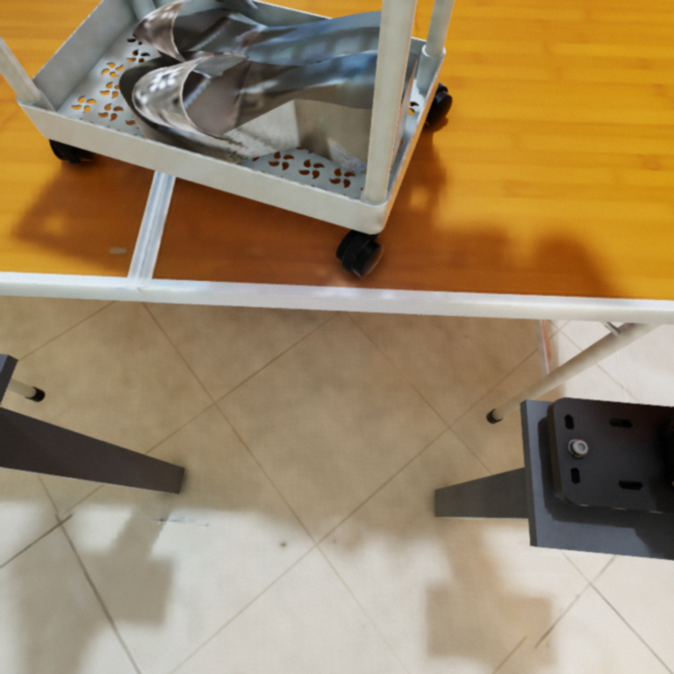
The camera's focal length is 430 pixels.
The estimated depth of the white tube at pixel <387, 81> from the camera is 0.230 m.
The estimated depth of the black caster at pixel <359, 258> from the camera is 0.358 m.
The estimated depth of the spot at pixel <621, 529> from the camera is 0.300 m.
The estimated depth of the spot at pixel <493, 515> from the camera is 0.594 m.
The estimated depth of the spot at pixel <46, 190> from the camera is 0.419 m.
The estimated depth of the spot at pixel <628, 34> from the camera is 0.510 m.
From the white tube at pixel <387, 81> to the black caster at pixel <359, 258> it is 0.146 m.
